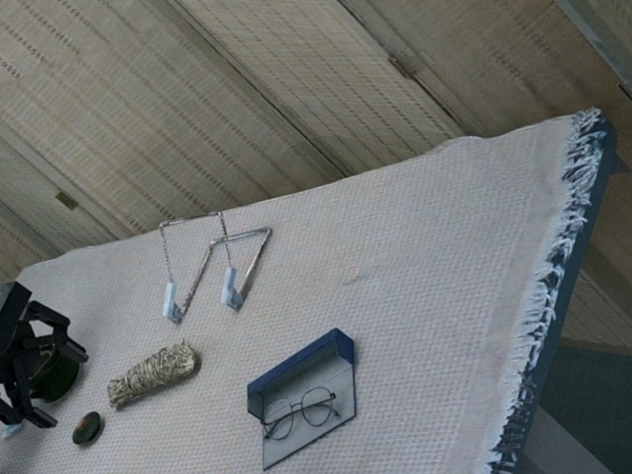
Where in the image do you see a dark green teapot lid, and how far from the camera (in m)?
(85, 432), 2.335 m

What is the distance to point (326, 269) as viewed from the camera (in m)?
2.182

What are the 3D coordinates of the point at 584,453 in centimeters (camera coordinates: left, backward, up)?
(-38.0, -208.4, -30.6)

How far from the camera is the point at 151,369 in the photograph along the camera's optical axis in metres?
2.264

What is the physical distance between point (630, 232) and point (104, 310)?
3.007ft

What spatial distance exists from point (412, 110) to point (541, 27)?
24.3 centimetres

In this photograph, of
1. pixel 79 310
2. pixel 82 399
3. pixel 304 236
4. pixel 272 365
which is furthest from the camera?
pixel 79 310

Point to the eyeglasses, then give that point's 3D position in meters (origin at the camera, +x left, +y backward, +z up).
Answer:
(314, 409), at (0.002, -1.960, -0.230)

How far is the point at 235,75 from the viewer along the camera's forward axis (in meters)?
2.549

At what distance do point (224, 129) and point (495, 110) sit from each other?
570 mm

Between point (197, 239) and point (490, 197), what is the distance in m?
0.673

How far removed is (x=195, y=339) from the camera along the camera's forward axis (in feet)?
7.594

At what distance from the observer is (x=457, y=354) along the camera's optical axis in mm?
1854

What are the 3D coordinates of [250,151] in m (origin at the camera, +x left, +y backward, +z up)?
(0.118, -2.667, 0.154)

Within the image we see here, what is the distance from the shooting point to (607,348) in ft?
8.989

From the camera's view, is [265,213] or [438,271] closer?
[438,271]

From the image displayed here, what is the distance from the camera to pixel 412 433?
1818mm

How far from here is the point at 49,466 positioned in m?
2.386

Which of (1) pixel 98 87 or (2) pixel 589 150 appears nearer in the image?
(2) pixel 589 150
